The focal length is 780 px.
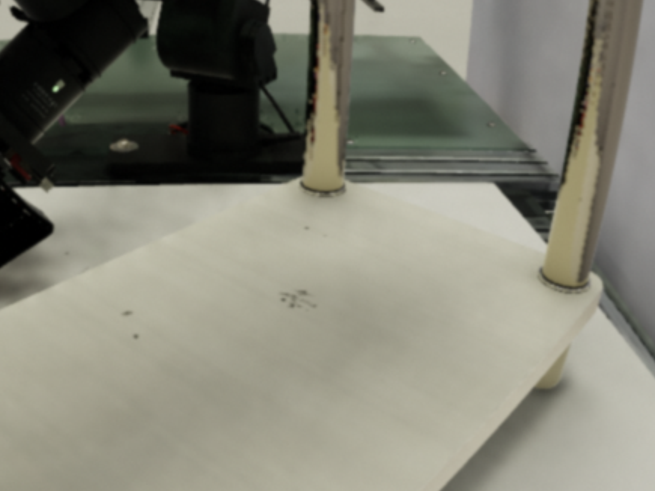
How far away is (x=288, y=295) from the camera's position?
0.37 metres

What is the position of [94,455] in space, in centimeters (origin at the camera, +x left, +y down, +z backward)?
(8.1, 7.5, -26.1)

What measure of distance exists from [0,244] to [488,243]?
289 millimetres

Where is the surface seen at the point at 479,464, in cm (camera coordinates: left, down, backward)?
(-7.5, 10.5, -36.4)

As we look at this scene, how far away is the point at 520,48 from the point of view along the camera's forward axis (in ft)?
2.55

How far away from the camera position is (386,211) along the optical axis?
45.8 centimetres

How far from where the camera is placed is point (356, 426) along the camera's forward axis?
0.948 feet

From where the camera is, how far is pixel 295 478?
26.2 centimetres

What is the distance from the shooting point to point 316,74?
1.441 ft

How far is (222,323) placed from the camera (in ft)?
1.13

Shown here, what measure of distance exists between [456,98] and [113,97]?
0.38 m

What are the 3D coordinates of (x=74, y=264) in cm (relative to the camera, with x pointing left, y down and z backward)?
(16.8, 1.3, -50.1)

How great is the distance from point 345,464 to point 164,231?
320 millimetres

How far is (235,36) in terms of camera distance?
58.4cm

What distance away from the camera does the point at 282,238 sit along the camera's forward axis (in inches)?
16.49
